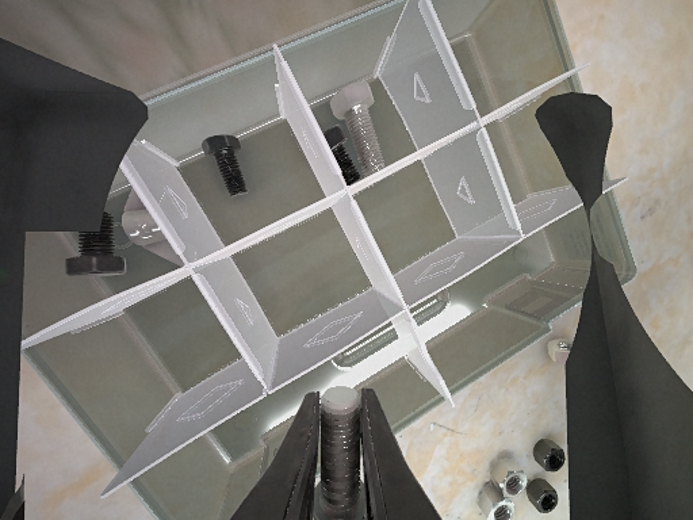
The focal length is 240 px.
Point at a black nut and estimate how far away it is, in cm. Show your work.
Pixel: (550, 448)
Endpoints: (540, 464), (558, 445)
Size in the image = √((558 − 540)² + (464 − 445)²) = 26 px
Real size ≈ 2.3 cm
Distance = focal length × real size / size in the image = 240 × 2.3 / 26 = 21.2 cm
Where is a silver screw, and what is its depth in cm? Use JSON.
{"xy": [360, 96], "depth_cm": 13.3}
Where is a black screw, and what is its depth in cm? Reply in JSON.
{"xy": [230, 172], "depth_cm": 13.5}
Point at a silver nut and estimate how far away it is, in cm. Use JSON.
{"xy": [502, 511], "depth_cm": 20.0}
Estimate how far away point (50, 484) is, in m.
0.145
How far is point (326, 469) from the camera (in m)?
0.088
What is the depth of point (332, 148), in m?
0.136
